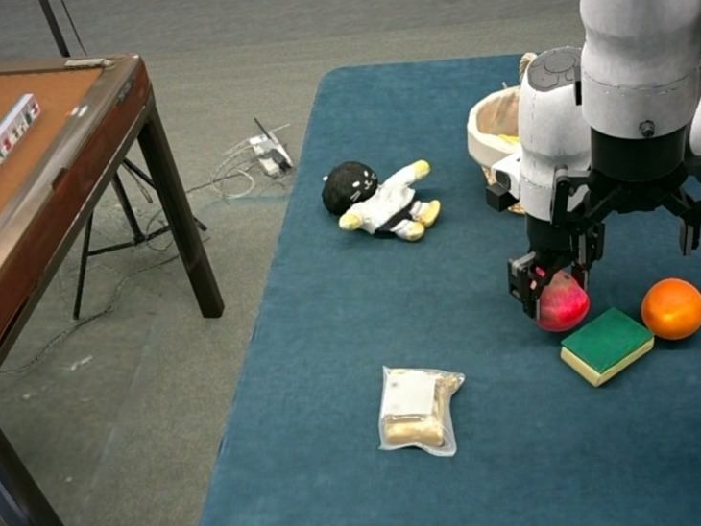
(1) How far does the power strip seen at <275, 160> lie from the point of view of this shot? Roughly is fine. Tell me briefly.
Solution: The camera is 2.9 m from the power strip seen at <275, 160>.
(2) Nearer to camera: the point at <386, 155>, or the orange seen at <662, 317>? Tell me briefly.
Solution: Should be the orange seen at <662, 317>.
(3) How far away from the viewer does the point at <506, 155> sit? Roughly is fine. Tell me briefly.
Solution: About 1.2 m from the camera.
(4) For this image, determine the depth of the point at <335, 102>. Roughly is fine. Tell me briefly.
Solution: Close to 1.6 m.
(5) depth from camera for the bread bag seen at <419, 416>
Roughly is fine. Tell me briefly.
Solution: Approximately 1.0 m.
